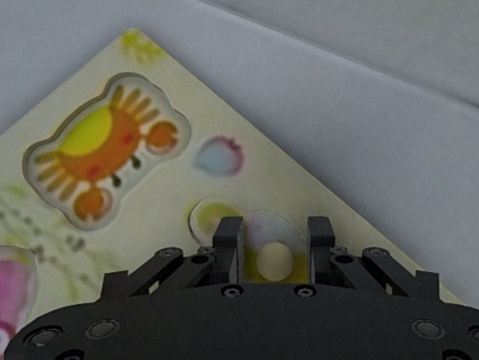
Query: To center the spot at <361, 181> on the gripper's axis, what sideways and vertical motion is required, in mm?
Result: You'd move 33 mm to the right and 14 mm up.
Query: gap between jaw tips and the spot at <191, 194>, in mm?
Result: About 37 mm.
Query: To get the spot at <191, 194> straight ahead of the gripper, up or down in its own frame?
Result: You'd move up.
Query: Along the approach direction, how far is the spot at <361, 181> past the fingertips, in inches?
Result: I'd say 1.1 in.
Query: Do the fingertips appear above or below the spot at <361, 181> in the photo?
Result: In the photo, the fingertips are below the spot at <361, 181>.
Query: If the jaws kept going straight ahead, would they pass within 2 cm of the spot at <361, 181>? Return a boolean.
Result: false
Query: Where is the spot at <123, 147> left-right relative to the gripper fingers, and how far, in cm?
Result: Just about 6.0 cm to the left.
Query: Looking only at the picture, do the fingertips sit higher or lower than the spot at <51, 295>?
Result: The fingertips are higher in the picture.
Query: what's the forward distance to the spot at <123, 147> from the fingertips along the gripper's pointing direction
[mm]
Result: Around 29 mm forward.
